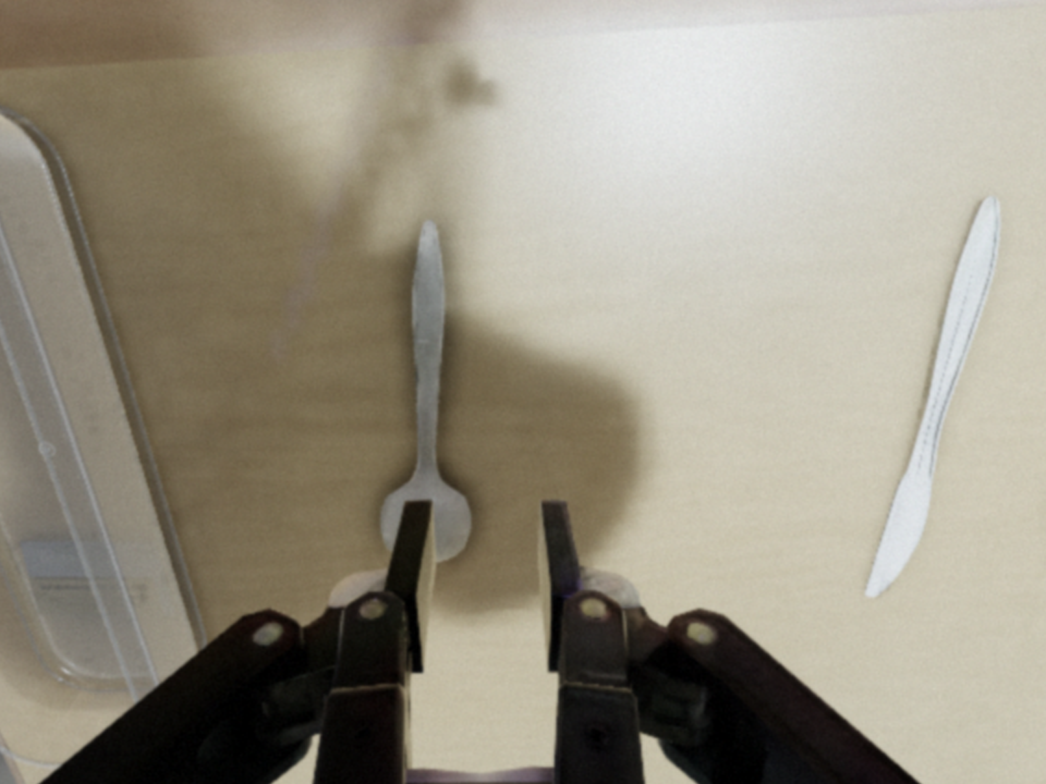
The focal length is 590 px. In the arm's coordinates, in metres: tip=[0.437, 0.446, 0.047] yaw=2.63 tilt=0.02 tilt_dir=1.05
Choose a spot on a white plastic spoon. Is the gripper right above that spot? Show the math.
White plastic spoon: at (425, 331)
Going straight down, the gripper lands at: (487, 419)
Error right in the picture ≈ -0.021 m
Error up in the picture ≈ 0.037 m
Picture right, in the arm's axes = (cos(yaw), sin(yaw)) = (cos(2.63), sin(2.63)) = (-0.872, 0.490)
Picture up, in the arm's axes = (-sin(yaw), cos(yaw)) = (-0.490, -0.872)
Move = error right × picture right + error up × picture up = -0.021 × (-0.872, 0.490) + 0.037 × (-0.490, -0.872) = (0.000, -0.043) m
New position = tip + move = (0.437, 0.446) + (0.000, -0.043) = (0.437, 0.403) m
Length of the move = √(0.000² + (-0.043)²) = 0.043 m
Lined up (within 0.02 m)? 0.043 ≥ 0.02, so no
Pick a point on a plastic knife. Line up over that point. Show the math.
Plastic knife: at (987, 213)
Going straight down, the gripper lands at: (487, 419)
Error right in the picture ≈ 0.166 m
Error up in the picture ≈ 0.077 m
Picture right, in the arm's axes = (cos(yaw), sin(yaw)) = (cos(2.63), sin(2.63)) = (-0.872, 0.490)
Picture up, in the arm's axes = (-sin(yaw), cos(yaw)) = (-0.490, -0.872)
Move = error right × picture right + error up × picture up = 0.166 × (-0.872, 0.490) + 0.077 × (-0.490, -0.872) = (-0.182, 0.014) m
New position = tip + move = (0.437, 0.446) + (-0.182, 0.014) = (0.255, 0.460) m
Length of the move = √((-0.182)² + 0.014²) = 0.183 m
Lined up to begin with (within 0.02 m)? 0.183 ≥ 0.02, so no
